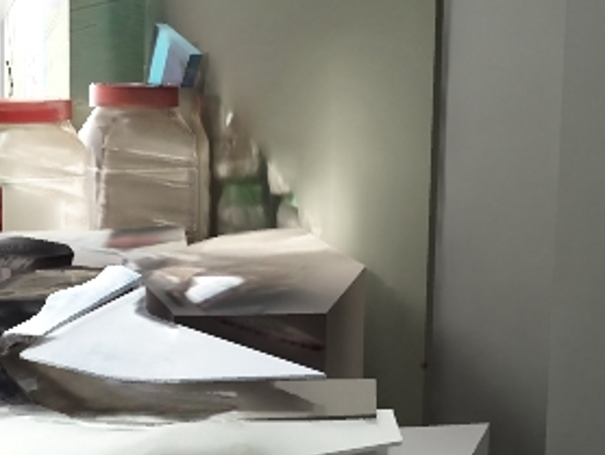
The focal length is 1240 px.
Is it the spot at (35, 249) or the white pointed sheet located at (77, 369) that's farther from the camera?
the spot at (35, 249)
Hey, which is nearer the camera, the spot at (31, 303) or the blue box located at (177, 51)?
the spot at (31, 303)
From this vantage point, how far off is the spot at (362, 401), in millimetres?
~935 mm
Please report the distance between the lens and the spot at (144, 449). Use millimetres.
~845 mm
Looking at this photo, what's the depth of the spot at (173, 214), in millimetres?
~1516 mm
